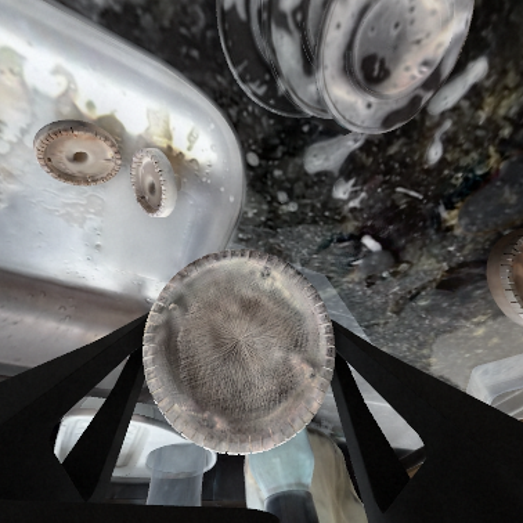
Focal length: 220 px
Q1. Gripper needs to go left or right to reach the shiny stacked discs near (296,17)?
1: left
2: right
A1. 2: right

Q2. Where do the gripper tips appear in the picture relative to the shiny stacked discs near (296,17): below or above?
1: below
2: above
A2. 1: below

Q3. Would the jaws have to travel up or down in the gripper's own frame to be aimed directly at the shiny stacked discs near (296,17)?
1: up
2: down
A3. 1: up

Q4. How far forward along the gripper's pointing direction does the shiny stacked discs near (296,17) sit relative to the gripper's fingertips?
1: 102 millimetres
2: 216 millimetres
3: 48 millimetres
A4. 3: 48 millimetres

